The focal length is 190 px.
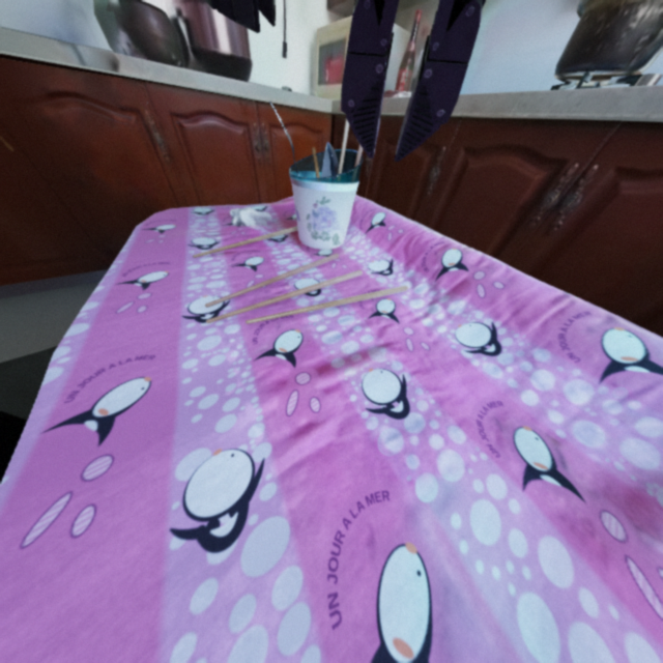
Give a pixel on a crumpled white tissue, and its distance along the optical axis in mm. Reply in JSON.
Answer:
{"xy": [241, 213], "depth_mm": 442}

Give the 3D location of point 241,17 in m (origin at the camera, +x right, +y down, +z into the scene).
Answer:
(-0.099, -0.348, 0.212)

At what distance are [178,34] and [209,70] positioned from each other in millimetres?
147

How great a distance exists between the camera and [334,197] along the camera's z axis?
31.7 centimetres

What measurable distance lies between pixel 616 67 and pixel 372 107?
1.06m

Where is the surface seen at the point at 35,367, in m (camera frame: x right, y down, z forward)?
(-0.602, 0.073, 0.390)

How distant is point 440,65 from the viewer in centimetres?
11.1

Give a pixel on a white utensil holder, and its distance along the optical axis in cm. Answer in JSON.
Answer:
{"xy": [319, 229], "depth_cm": 35.3}

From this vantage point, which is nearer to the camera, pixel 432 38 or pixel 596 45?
pixel 432 38

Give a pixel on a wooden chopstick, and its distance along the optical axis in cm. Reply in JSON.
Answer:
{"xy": [384, 293], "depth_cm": 28.7}

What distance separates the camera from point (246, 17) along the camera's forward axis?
0.695 feet

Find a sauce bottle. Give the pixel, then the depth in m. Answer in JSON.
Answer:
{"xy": [407, 76], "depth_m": 1.003}

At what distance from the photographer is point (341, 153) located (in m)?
0.35

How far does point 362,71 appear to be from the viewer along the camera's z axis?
0.397ft

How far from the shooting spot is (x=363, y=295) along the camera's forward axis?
0.904ft

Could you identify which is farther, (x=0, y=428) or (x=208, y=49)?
(x=208, y=49)

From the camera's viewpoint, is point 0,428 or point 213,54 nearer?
point 0,428

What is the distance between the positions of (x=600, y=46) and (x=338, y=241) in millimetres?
974

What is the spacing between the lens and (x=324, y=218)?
0.34 m

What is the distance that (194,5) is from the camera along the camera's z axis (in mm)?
778

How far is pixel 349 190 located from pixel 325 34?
5.822ft
